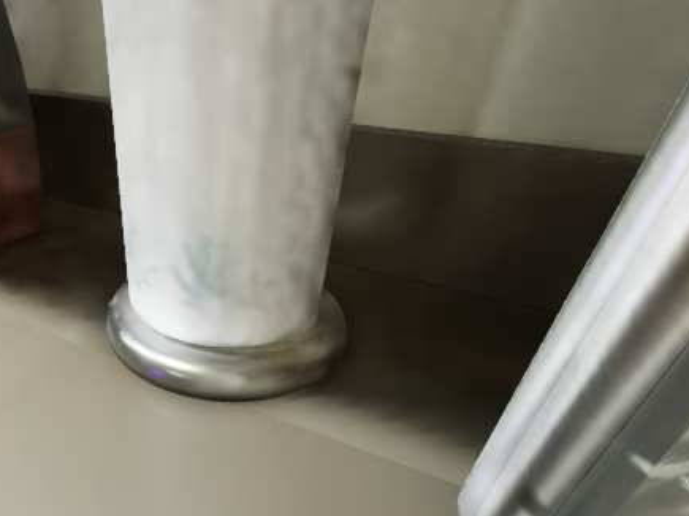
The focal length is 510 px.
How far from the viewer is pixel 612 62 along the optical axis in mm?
387

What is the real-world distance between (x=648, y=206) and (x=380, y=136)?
26.6 centimetres

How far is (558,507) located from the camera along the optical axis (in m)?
0.176

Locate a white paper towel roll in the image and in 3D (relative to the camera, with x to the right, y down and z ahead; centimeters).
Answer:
[208, 60], at (-6.0, -7.8, 21.8)

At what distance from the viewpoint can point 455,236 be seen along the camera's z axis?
422 mm

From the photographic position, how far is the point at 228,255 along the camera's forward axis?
259mm

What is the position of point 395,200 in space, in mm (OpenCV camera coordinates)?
(23, -35, 420)

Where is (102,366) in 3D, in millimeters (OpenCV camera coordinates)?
(-151, 67, 283)

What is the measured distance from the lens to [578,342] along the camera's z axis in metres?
0.169

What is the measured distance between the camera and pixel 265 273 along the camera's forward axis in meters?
0.272

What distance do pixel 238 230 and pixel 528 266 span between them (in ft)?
0.773

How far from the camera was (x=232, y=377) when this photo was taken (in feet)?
0.910

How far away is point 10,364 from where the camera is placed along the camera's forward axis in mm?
266
